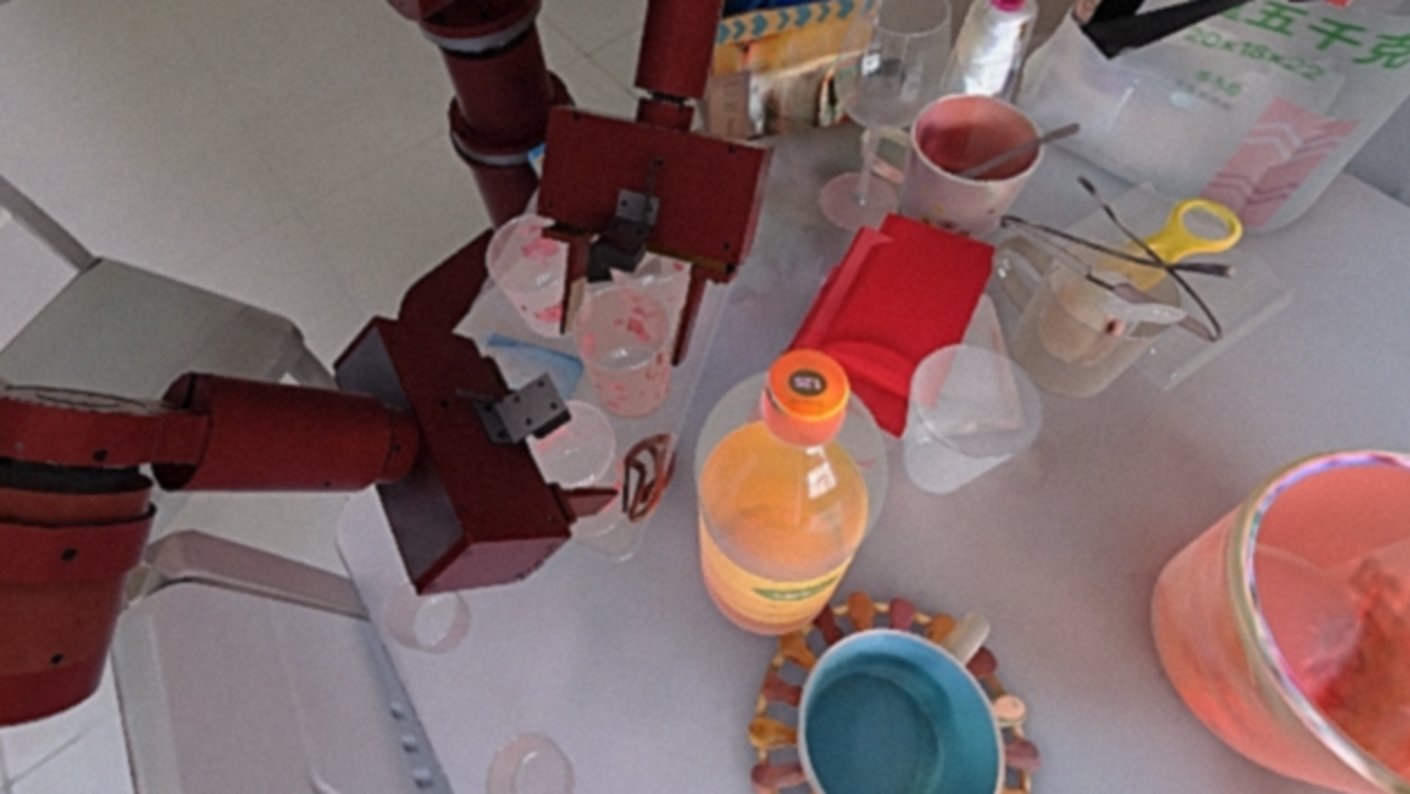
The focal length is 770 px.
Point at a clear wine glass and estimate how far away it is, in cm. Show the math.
Location: (871, 86)
Endpoints: (834, 86), (917, 119)
Size in pixels = sqrt((917 - 834)**2 + (119 - 86)**2) = 89 px
Real size ~ 6.4 cm
Distance = focal length * real size / size in pixels = 770 * 6.4 / 89 = 55.4 cm
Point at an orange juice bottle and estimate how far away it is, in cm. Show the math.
Location: (772, 563)
Endpoints: (697, 486), (869, 528)
Size in pixels = sqrt((869 - 697)**2 + (528 - 486)**2) = 177 px
Real size ~ 7.5 cm
Distance = focal length * real size / size in pixels = 770 * 7.5 / 177 = 32.6 cm
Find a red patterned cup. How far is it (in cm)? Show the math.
Location: (628, 354)
Endpoints: (620, 285), (620, 418)
Size in pixels = 418 - 285 = 133 px
Real size ~ 10.1 cm
Distance = focal length * real size / size in pixels = 770 * 10.1 / 133 = 58.5 cm
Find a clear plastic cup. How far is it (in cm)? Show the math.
Location: (997, 421)
Endpoints: (904, 444), (1026, 373)
Size in pixels = sqrt((1026 - 904)**2 + (444 - 373)**2) = 141 px
Real size ~ 8.7 cm
Distance = focal length * real size / size in pixels = 770 * 8.7 / 141 = 47.5 cm
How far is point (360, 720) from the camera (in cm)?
45.6
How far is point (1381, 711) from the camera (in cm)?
44.0
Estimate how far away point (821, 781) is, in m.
0.43
